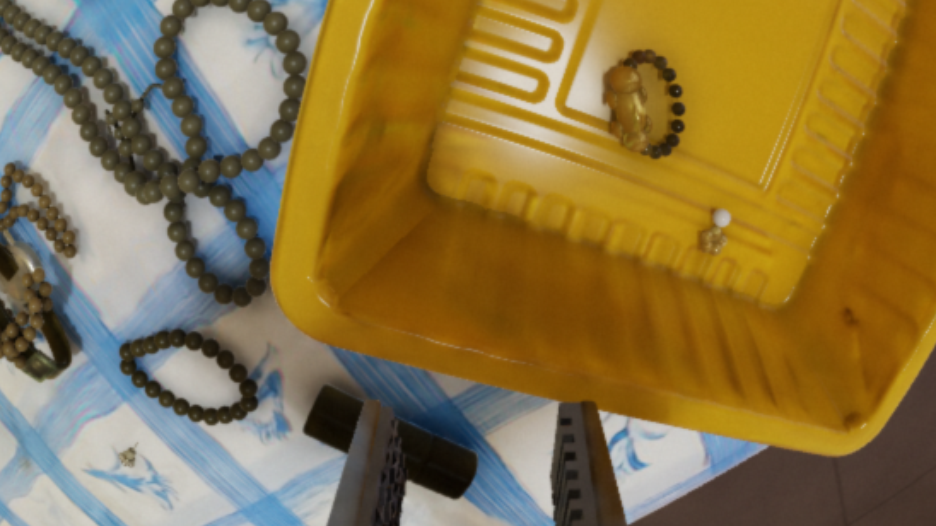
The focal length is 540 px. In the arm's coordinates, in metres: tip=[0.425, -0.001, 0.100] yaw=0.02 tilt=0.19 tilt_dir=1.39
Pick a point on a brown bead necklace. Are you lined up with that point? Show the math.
Brown bead necklace: pixel (4, 338)
Where the gripper would land: (479, 350)
Offset right in the picture ~ -0.207 m
Offset up in the picture ~ -0.009 m, after correcting for the viewing angle (in raw pixels, the point is above the landing spot)
Picture right, in the arm's axes = (cos(yaw), sin(yaw)) = (cos(0.02), sin(0.02)) = (1.000, 0.020)
Picture up, in the arm's axes = (-sin(yaw), cos(yaw)) = (-0.020, 1.000)
Move = offset right * picture right + offset up * picture up = -0.207 * (1.000, 0.020) + (-0.009) * (-0.020, 1.000) = (-0.207, -0.013) m
Target = tip + move = (0.425, -0.001) + (-0.207, -0.013) = (0.218, -0.014) m
Length of the move = sqrt((-0.207)**2 + (-0.013)**2) = 0.207 m
Lined up (within 0.02 m)? 0.207 >= 0.02, so no
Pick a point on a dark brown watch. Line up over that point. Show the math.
Dark brown watch: pixel (11, 265)
Where the gripper would land: (479, 350)
Offset right in the picture ~ -0.220 m
Offset up in the picture ~ 0.014 m
Picture right, in the arm's axes = (cos(yaw), sin(yaw)) = (cos(0.02), sin(0.02)) = (1.000, 0.020)
Picture up, in the arm's axes = (-sin(yaw), cos(yaw)) = (-0.020, 1.000)
Move = offset right * picture right + offset up * picture up = -0.220 * (1.000, 0.020) + 0.014 * (-0.020, 1.000) = (-0.220, 0.010) m
Target = tip + move = (0.425, -0.001) + (-0.220, 0.010) = (0.205, 0.009) m
Length of the move = sqrt((-0.220)**2 + 0.010**2) = 0.220 m
Already lined up (within 0.02 m)? 0.220 >= 0.02, so no
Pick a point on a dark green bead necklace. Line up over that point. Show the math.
Dark green bead necklace: pixel (164, 48)
Where the gripper would land: (479, 350)
Offset right in the picture ~ -0.110 m
Offset up in the picture ~ 0.090 m
Picture right, in the arm's axes = (cos(yaw), sin(yaw)) = (cos(0.02), sin(0.02)) = (1.000, 0.020)
Picture up, in the arm's axes = (-sin(yaw), cos(yaw)) = (-0.020, 1.000)
Move = offset right * picture right + offset up * picture up = -0.110 * (1.000, 0.020) + 0.090 * (-0.020, 1.000) = (-0.112, 0.088) m
Target = tip + move = (0.425, -0.001) + (-0.112, 0.088) = (0.313, 0.087) m
Length of the move = sqrt((-0.112)**2 + 0.088**2) = 0.142 m
Already lined up (within 0.02 m)? 0.142 >= 0.02, so no
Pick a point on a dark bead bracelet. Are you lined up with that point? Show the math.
Dark bead bracelet: pixel (181, 403)
Where the gripper would land: (479, 350)
Offset right in the picture ~ -0.139 m
Offset up in the picture ~ -0.061 m
Picture right, in the arm's axes = (cos(yaw), sin(yaw)) = (cos(0.02), sin(0.02)) = (1.000, 0.020)
Picture up, in the arm's axes = (-sin(yaw), cos(yaw)) = (-0.020, 1.000)
Move = offset right * picture right + offset up * picture up = -0.139 * (1.000, 0.020) + (-0.061) * (-0.020, 1.000) = (-0.138, -0.064) m
Target = tip + move = (0.425, -0.001) + (-0.138, -0.064) = (0.287, -0.065) m
Length of the move = sqrt((-0.138)**2 + (-0.064)**2) = 0.152 m
Lined up (within 0.02 m)? 0.152 >= 0.02, so no
